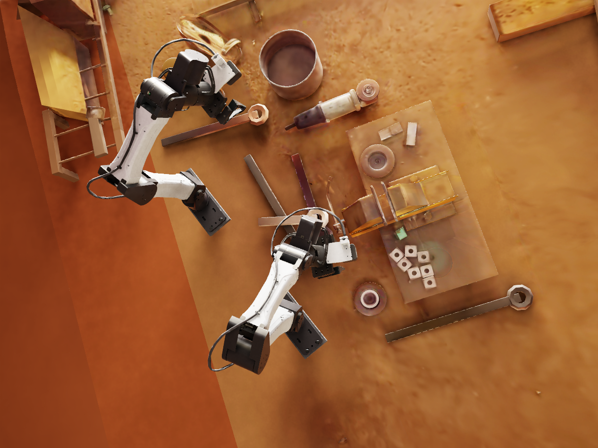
How far off is the flat rectangular board at [447, 241] from whoever took this picture? Answer in m. Round it. Number only.
Answer: 1.7
dist the flat rectangular board at [447, 241] to the round flanged disc at [367, 301]? Answer in m. Round it. Number only.
Answer: 0.3
Could you work out the distance between the yellow box at [61, 90] and the metal bucket at [296, 68]? Answer in m. Round it. Number only.
Answer: 0.8
Estimate the distance between the camera and the metal bucket at [296, 68]. Answer in m. Round it. Number only.
Answer: 2.0
Guess how far the surface at [299, 34] is from the lens. Answer in m. Round it. Number only.
Answer: 1.9
What's the z-distance of the round flanged disc at [367, 301] from the camera? Answer in m. Round it. Number only.
Answer: 1.8
